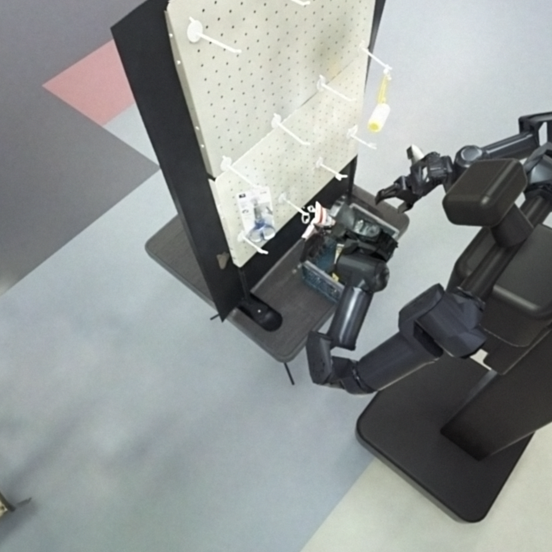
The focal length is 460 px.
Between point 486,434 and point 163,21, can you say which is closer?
point 163,21

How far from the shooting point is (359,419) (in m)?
1.912

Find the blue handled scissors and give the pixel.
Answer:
(254,208)

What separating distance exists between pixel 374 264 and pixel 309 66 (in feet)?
1.626

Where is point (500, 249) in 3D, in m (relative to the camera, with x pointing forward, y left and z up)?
(0.977, -0.472, 0.055)

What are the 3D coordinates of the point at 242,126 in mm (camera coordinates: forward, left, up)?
(1033, 76, 335)

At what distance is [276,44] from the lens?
96.2 cm

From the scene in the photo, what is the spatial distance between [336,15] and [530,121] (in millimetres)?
627

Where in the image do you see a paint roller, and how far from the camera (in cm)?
(379,113), 133.8 cm

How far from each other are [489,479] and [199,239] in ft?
4.720

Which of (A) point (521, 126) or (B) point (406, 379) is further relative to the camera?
(B) point (406, 379)

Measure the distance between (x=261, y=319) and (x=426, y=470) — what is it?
2.928 feet

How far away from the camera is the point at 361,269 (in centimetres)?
110.9

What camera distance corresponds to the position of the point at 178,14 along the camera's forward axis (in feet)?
2.448

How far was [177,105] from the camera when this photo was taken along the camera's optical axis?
0.894 m

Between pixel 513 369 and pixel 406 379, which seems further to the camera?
pixel 406 379

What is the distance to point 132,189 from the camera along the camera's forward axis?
2944 mm

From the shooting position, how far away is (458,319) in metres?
0.881

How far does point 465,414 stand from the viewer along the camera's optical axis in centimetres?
156.1
